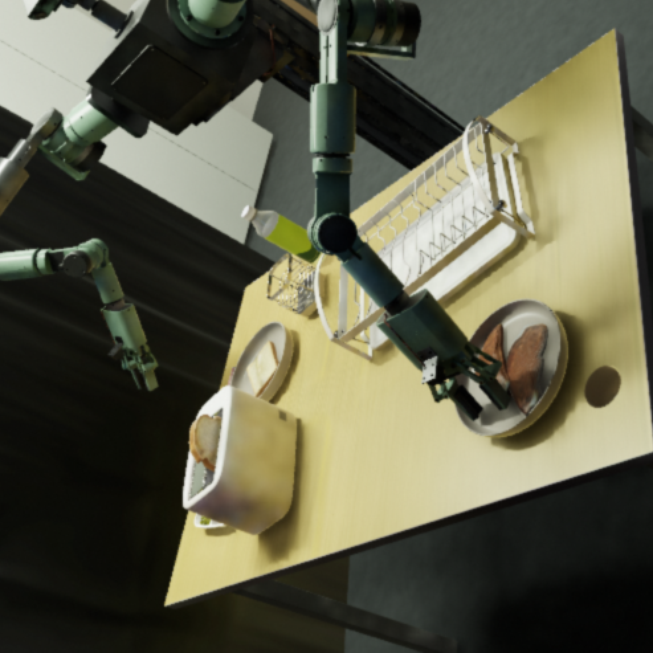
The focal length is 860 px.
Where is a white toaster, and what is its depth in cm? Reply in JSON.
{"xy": [224, 496], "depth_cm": 148.9}
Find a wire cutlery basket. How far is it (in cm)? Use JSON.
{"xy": [309, 303], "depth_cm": 188.4}
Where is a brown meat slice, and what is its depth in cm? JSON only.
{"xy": [519, 371], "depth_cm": 123.0}
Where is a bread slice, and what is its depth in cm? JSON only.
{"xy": [203, 435], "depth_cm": 152.8}
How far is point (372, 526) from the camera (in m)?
1.356
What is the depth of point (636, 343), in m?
1.119
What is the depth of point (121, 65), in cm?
175.9
